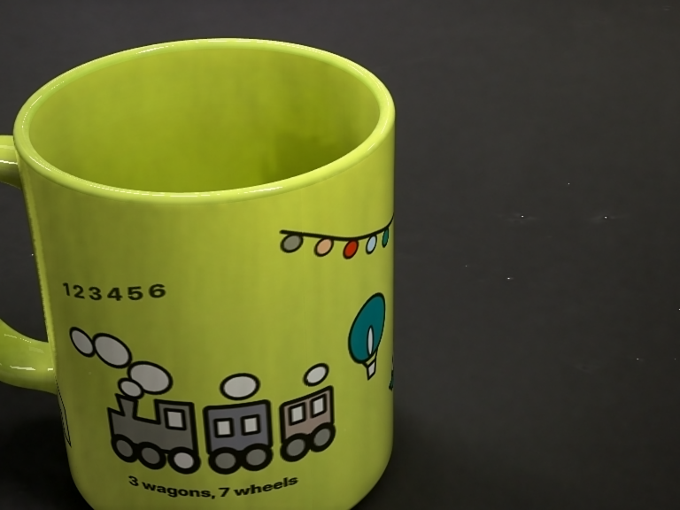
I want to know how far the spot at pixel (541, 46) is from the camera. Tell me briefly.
0.599 m.
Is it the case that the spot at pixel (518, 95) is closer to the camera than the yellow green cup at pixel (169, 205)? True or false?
false
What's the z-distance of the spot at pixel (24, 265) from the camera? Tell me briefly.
Around 0.458 m.
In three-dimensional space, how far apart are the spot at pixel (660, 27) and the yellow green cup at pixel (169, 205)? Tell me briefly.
~0.374 m
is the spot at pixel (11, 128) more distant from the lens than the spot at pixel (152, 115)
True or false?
true
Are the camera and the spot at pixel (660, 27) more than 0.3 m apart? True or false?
true
